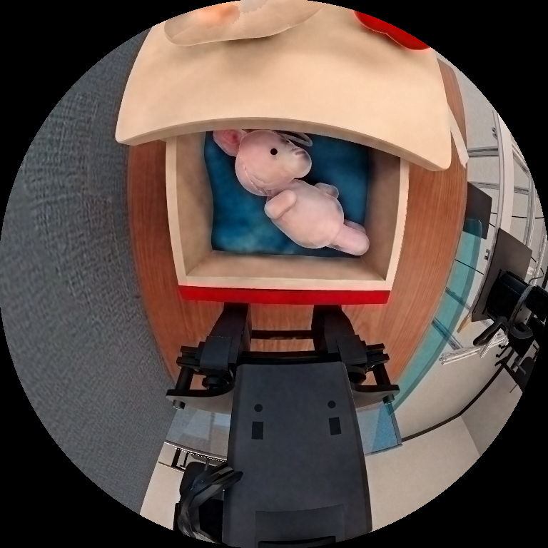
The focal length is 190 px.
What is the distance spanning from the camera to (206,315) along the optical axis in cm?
20.5

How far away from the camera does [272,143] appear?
7.1 cm

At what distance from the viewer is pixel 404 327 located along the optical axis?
0.202 meters

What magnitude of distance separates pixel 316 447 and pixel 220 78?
111 millimetres

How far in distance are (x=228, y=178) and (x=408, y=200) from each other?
16.6cm

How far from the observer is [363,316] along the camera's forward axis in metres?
0.196

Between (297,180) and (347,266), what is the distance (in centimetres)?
5.6

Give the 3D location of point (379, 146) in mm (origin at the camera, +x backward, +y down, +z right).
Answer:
(-54, -49, 41)

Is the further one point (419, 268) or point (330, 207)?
point (419, 268)

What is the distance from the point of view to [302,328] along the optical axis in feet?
0.672

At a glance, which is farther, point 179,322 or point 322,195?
point 179,322

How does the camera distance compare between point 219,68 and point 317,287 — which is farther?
point 317,287

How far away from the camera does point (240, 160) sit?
0.077 m

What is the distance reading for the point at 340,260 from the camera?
11.6 cm

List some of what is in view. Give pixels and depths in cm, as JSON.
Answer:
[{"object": "pink plush rabbit", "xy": [312, 211], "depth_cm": 8.6}, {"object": "drawer", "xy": [296, 280], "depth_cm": 8.9}]

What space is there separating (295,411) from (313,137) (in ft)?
0.420

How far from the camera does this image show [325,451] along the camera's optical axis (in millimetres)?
26

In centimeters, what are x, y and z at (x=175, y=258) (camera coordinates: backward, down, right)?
(-8.7, -0.8, -5.0)
